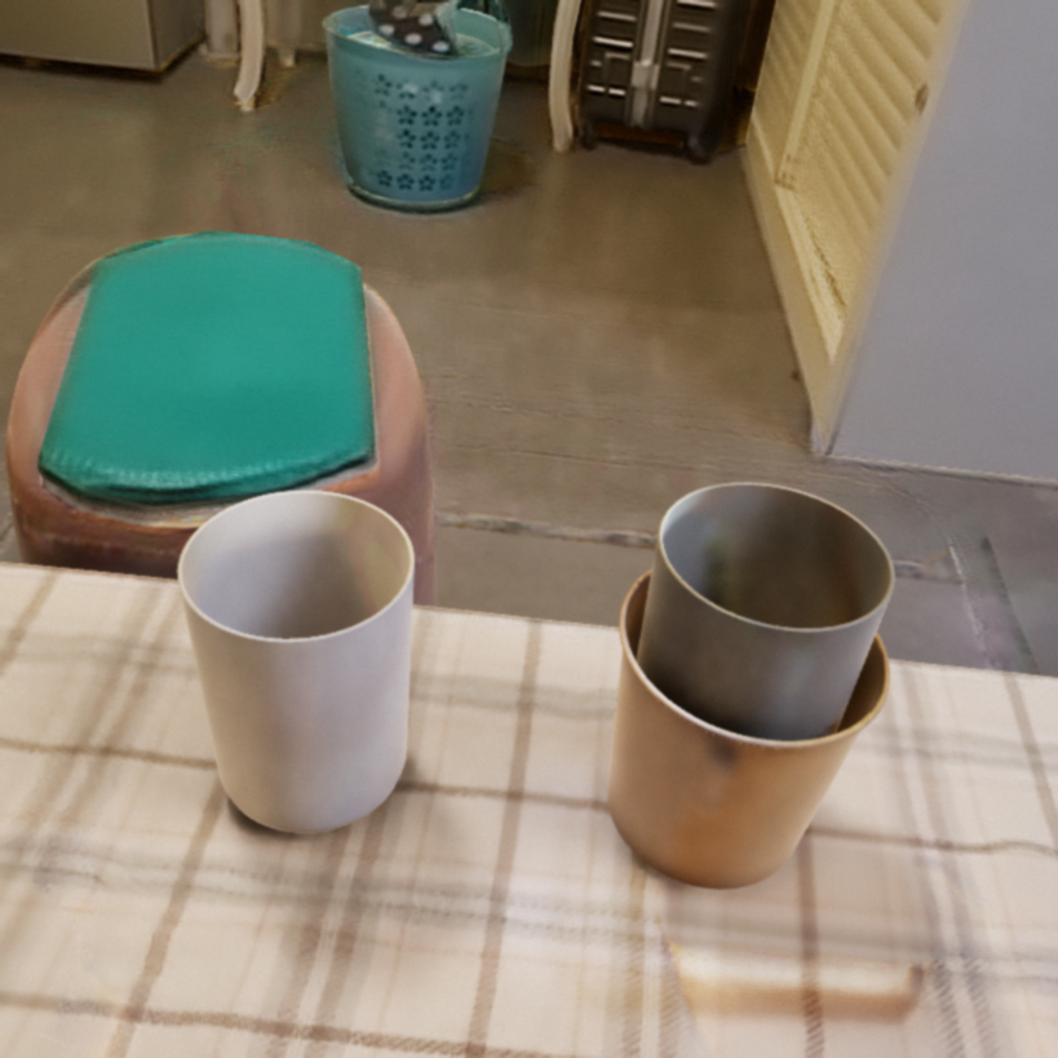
the cup at 310,591, width
Report lengths in centimetres.
Answer:
6.8 cm
Work out how long the cup at 310,591 is. Report lengths in centimetres.
Answer:
11.7 cm
